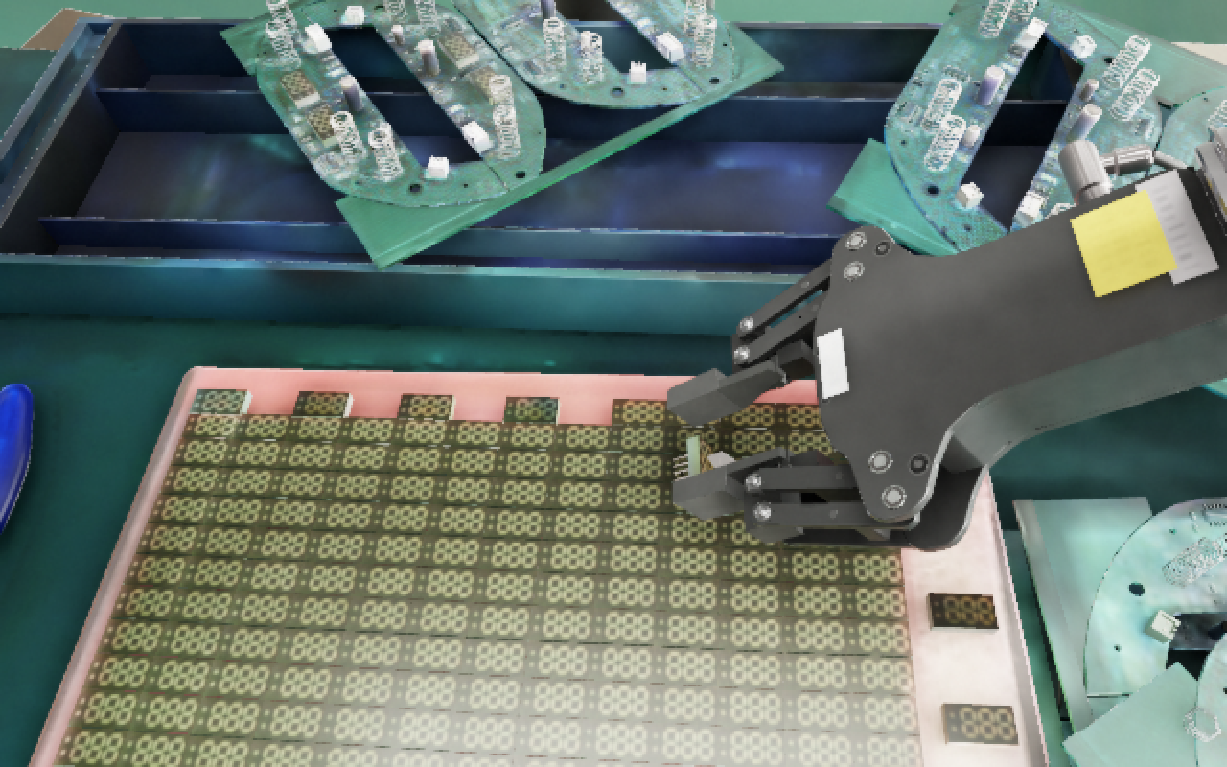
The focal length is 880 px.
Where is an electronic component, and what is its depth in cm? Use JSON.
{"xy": [539, 405], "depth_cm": 30.9}
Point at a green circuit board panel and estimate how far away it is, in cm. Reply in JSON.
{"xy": [361, 156], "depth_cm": 36.2}
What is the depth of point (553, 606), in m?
0.27
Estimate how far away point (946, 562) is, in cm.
27.5
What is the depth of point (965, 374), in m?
0.21
